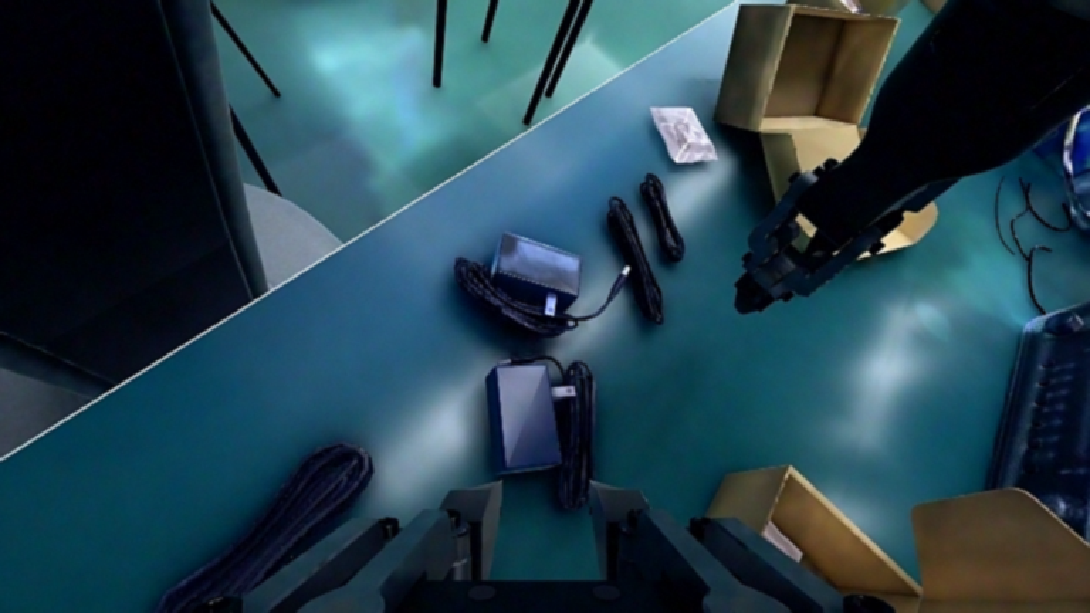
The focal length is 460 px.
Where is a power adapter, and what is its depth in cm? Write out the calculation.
Pixel: (528, 385)
Opposite edges: (489, 430), (594, 432)
Size in pixels = √((594 - 489)² + (432 - 430)²) = 105 px
Actual size ≈ 6.0 cm
Depth = focal length · actual size / size in pixels = 460 · 6.0 / 105 = 26.3 cm
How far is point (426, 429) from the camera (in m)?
0.259
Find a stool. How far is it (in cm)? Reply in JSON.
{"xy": [237, 129], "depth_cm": 80.4}
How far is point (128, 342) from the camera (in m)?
0.426
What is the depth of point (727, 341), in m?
0.360
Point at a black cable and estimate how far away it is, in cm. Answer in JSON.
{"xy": [666, 246], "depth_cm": 37.0}
